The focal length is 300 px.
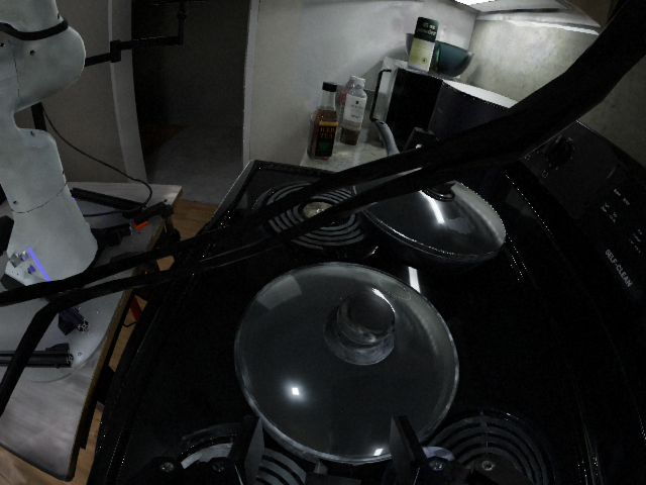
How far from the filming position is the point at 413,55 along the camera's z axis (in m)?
0.84

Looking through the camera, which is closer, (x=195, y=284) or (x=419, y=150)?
(x=419, y=150)

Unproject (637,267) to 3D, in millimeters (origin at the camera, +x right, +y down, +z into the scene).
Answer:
(389, 31, 221)

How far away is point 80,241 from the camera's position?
38.6cm

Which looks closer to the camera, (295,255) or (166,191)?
(295,255)

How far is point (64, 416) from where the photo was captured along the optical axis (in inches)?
9.78

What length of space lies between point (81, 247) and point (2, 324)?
0.763ft

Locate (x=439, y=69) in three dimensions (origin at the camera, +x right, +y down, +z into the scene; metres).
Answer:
(0.418, -0.621, 0.892)

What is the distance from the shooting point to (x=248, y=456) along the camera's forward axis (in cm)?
9.4

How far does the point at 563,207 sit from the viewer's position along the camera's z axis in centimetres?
37.1

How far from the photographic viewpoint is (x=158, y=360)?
272mm

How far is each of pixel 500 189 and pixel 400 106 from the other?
1.406ft

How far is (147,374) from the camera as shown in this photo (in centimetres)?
25.2

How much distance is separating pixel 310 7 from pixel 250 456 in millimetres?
1483

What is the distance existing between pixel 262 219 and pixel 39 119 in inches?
35.34

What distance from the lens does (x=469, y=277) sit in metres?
0.44

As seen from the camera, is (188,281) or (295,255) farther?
(295,255)
